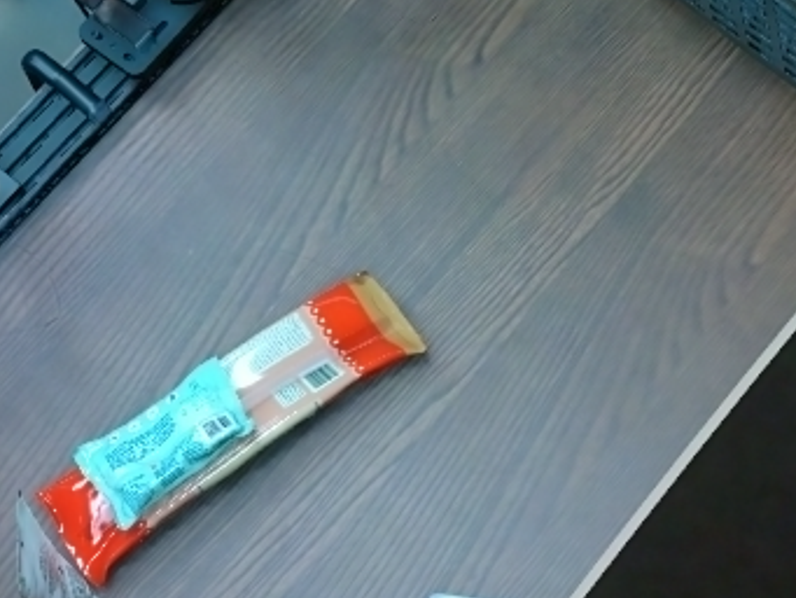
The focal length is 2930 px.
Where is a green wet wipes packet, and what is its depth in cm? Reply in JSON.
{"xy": [183, 452], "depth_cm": 217.8}
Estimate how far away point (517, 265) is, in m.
2.288
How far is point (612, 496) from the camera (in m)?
2.192
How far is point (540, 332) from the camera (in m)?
2.259
